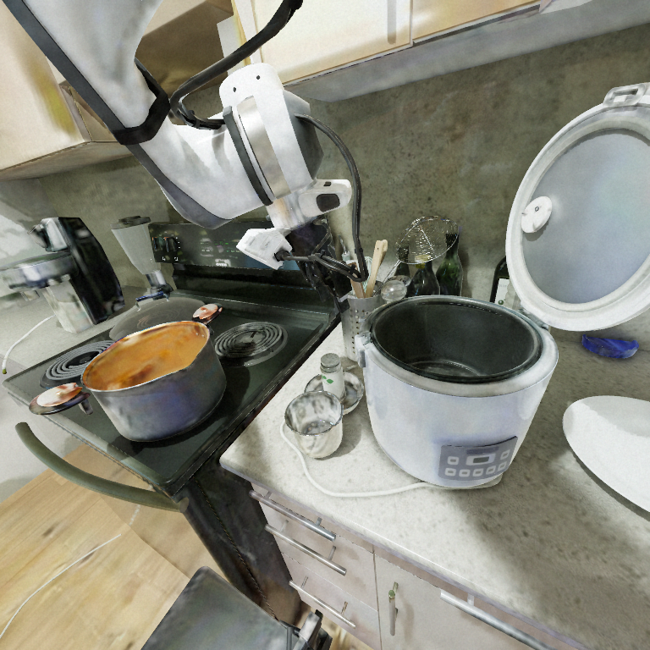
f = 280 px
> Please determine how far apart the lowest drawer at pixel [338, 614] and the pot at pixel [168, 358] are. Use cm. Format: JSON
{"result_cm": 76.0}
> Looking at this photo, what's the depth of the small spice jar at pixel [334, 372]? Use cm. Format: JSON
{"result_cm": 57.7}
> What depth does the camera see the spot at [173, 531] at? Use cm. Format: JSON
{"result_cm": 64.5}
